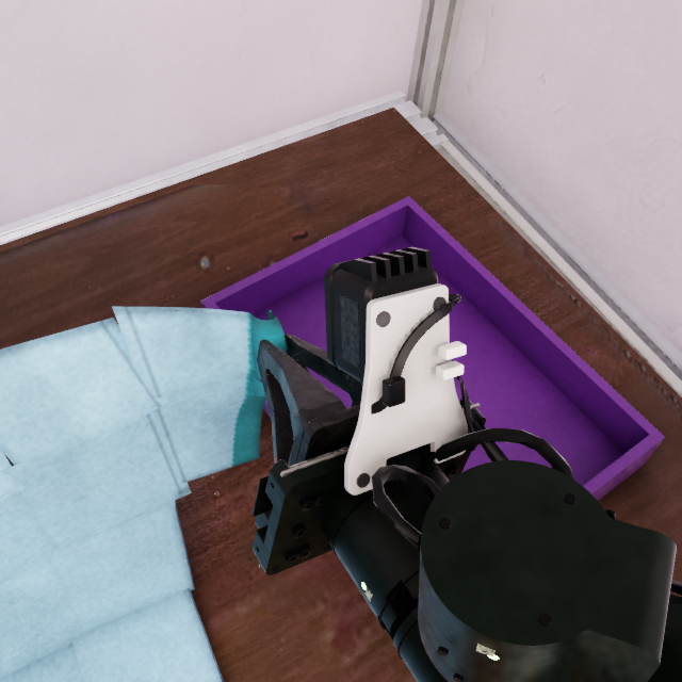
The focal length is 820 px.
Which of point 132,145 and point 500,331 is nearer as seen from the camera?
point 500,331

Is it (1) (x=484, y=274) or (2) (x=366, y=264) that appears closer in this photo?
(2) (x=366, y=264)

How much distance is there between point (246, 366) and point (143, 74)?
0.387 metres

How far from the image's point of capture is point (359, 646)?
1.740 feet

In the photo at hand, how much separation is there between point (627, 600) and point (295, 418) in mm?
161

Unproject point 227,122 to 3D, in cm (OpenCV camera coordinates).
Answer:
(-11.0, -21.1, 79.6)

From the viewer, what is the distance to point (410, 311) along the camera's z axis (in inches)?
11.99

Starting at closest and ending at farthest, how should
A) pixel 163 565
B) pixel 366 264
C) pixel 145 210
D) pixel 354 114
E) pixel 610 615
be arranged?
1. pixel 610 615
2. pixel 366 264
3. pixel 163 565
4. pixel 145 210
5. pixel 354 114

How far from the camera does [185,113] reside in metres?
0.761

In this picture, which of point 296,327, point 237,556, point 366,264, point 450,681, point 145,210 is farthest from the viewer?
point 145,210

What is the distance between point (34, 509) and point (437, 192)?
1.582 ft

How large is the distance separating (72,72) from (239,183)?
0.173 meters

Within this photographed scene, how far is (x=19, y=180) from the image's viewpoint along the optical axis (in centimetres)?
71.7

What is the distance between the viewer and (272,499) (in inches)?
12.88

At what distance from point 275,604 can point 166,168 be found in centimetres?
44.4

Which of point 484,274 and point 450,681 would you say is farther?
point 484,274

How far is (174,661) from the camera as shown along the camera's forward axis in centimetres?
51.0

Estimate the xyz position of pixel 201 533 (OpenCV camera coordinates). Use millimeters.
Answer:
(-96, 132, 568)

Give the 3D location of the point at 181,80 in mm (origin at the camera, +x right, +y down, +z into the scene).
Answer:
(-141, -231, 731)

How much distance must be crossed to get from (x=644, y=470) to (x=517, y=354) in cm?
13.1

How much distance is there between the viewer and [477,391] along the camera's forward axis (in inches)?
25.42

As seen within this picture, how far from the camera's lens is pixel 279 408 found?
0.397 metres

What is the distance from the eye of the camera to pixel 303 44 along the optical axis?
776mm
